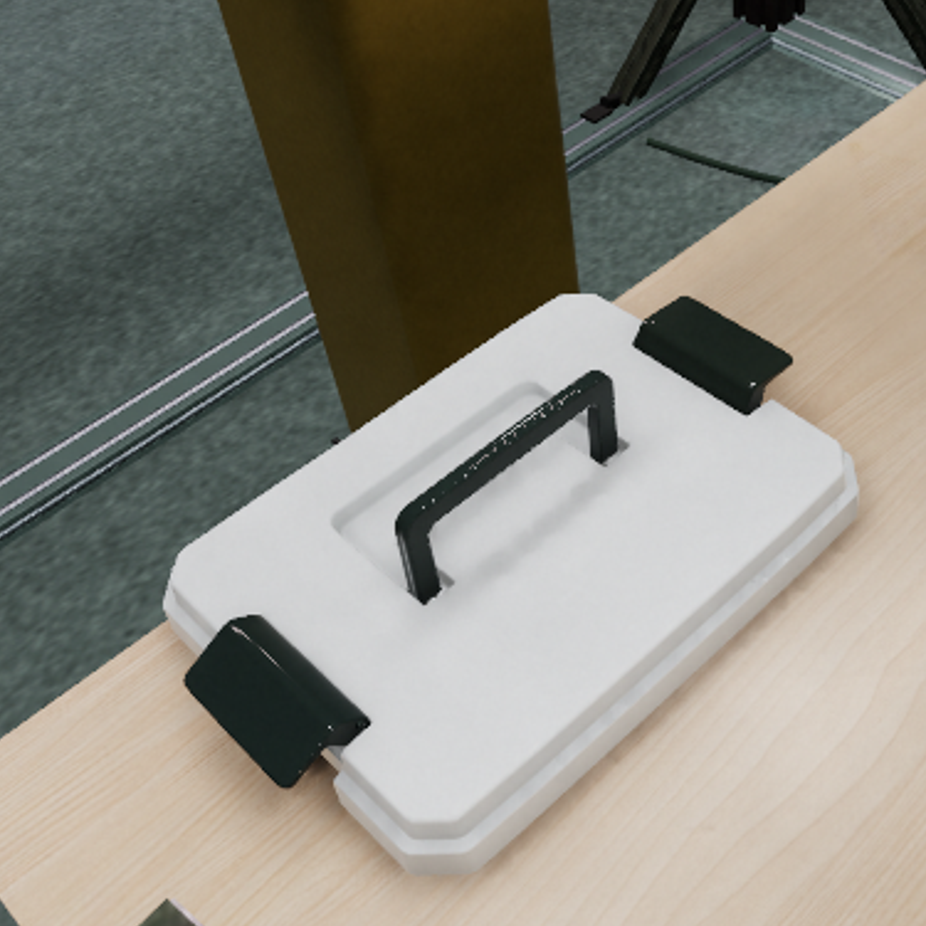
Along its longest axis, the white box lid measures 264 mm.
